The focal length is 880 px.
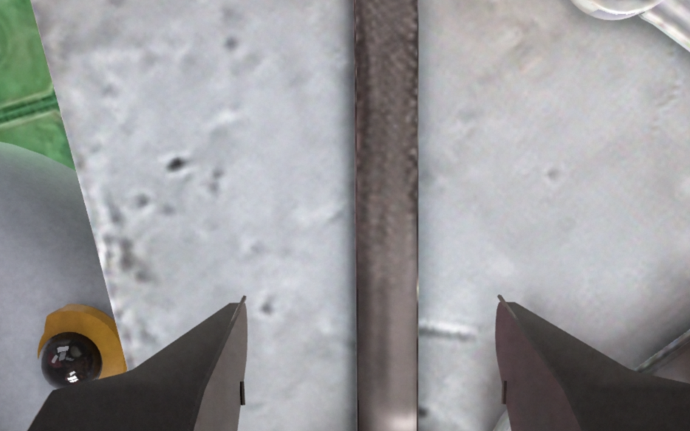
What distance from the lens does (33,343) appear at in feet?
1.974

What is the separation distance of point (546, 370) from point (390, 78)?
74 mm

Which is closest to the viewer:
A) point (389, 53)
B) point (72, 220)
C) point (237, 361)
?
point (237, 361)

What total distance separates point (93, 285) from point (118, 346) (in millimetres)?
47

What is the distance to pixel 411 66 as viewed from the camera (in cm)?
14.1

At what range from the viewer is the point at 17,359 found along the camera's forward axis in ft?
1.975

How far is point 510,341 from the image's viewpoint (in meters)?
0.096

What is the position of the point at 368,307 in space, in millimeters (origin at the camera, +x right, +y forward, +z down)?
(4, 146, 15)

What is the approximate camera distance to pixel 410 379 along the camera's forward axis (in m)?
0.147

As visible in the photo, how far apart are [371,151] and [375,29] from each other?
0.020m

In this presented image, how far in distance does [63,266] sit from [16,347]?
0.205 feet

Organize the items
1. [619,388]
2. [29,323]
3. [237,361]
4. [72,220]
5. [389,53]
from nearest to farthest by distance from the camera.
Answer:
1. [619,388]
2. [237,361]
3. [389,53]
4. [29,323]
5. [72,220]

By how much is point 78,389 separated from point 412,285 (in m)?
0.082

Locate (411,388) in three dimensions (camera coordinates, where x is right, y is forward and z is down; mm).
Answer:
(11, 148, 29)

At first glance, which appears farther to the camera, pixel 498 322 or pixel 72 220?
pixel 72 220

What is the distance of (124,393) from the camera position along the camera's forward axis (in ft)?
0.230

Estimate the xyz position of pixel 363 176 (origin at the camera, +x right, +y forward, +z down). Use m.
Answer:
(0.003, 0.143, -0.006)

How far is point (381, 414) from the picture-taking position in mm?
148

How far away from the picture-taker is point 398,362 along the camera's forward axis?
0.147 meters

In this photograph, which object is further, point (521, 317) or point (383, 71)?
point (383, 71)

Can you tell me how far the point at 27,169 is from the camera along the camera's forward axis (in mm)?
677

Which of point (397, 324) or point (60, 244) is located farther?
point (60, 244)
